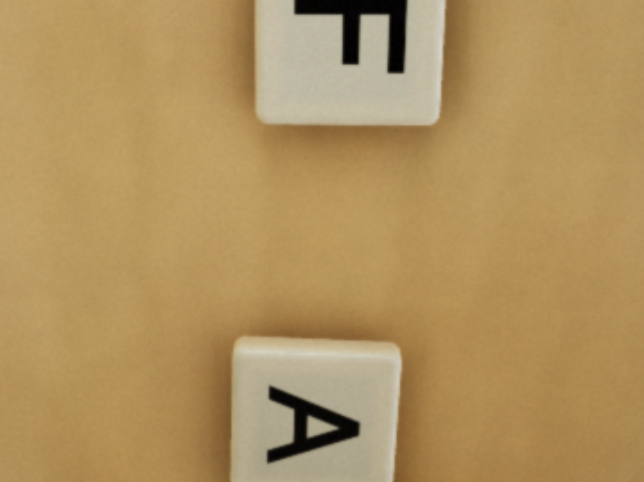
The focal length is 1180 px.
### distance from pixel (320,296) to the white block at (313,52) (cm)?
2.9 cm

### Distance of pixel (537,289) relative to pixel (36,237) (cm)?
5.6 cm

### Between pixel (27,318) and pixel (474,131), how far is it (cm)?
5.4 cm

